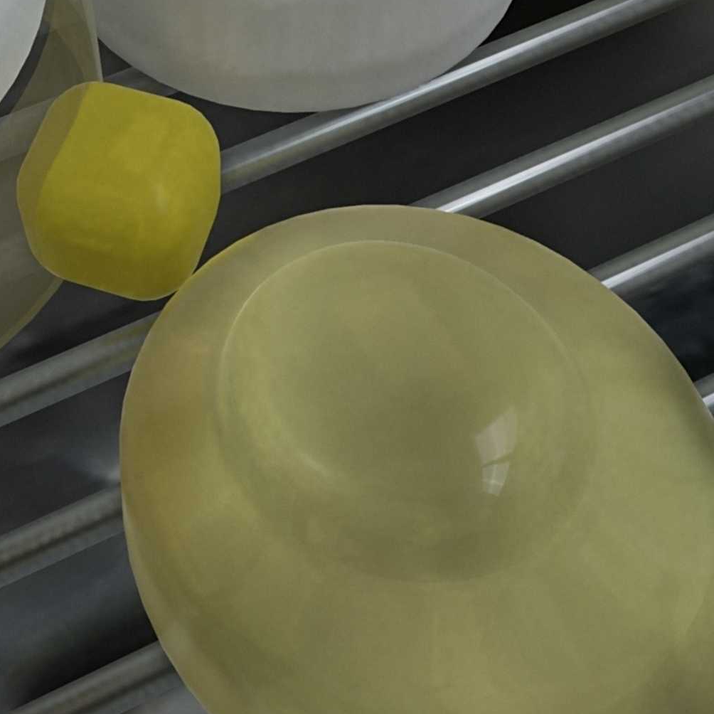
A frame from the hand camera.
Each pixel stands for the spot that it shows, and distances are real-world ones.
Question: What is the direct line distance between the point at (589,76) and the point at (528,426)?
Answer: It's about 6.2in.

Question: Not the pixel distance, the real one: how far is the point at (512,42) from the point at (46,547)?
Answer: Looks like 3.7in.

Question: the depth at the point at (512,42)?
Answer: It's 6.2in away.

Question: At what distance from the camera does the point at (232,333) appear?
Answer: It's about 3.4in away.

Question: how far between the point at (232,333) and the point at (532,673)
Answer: 1.4in

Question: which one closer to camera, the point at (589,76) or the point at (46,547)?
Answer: Looks like the point at (46,547).

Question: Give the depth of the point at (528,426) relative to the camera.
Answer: 3.2in, roughly.

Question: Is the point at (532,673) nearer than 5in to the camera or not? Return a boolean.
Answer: True

